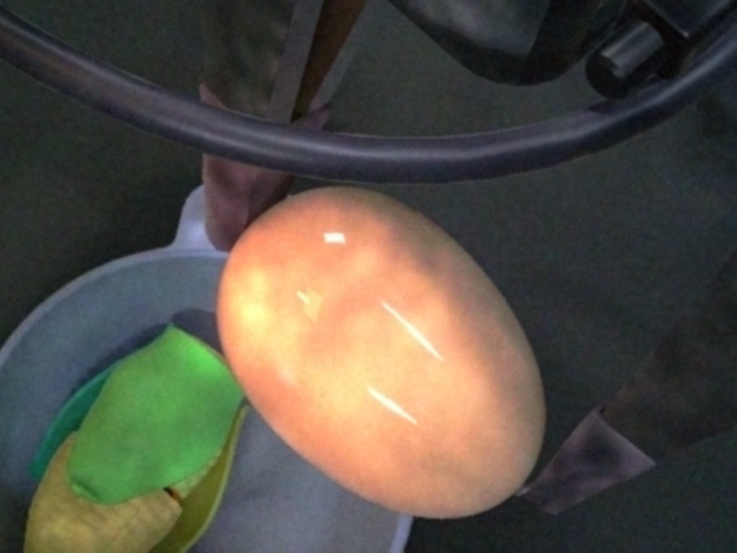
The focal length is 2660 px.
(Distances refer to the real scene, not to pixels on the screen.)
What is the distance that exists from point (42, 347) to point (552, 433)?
0.474ft

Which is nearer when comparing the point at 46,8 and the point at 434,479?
the point at 434,479

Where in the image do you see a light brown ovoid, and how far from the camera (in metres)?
(349, 340), 0.413 metres

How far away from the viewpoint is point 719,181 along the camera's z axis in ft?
2.504

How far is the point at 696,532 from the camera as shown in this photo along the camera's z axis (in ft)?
2.414

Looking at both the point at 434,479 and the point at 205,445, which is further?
the point at 205,445

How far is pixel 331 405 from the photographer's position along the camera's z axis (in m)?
0.415

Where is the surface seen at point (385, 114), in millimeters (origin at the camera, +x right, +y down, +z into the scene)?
(5, -47, 772)

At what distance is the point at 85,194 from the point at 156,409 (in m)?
0.093

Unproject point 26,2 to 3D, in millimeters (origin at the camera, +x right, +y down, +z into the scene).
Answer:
(-101, -81, 785)

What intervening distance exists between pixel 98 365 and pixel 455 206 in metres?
0.112

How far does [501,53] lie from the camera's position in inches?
11.44

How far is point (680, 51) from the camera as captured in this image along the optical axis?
276 millimetres

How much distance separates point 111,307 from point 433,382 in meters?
0.323

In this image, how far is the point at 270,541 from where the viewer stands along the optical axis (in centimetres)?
73.5

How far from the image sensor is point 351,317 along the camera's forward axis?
413 millimetres

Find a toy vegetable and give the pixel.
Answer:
(119,459)

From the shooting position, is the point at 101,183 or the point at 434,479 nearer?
the point at 434,479

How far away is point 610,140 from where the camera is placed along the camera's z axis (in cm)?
27.8
